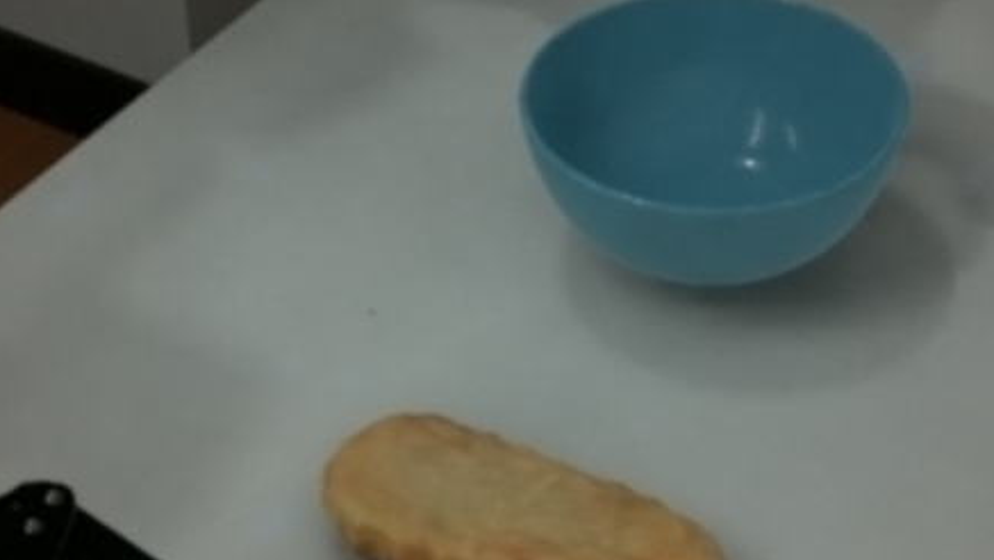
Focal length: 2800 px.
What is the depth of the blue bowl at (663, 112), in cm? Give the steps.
Real span: about 14.3 cm
Edges: (526, 137), (903, 137)
Span in the image = 903 - 526 = 377 px
Distance = focal length * real span / span in the image = 2800 * 14.3 / 377 = 106.2 cm
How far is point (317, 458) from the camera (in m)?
1.046
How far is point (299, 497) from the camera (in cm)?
103.0
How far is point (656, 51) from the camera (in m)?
1.153
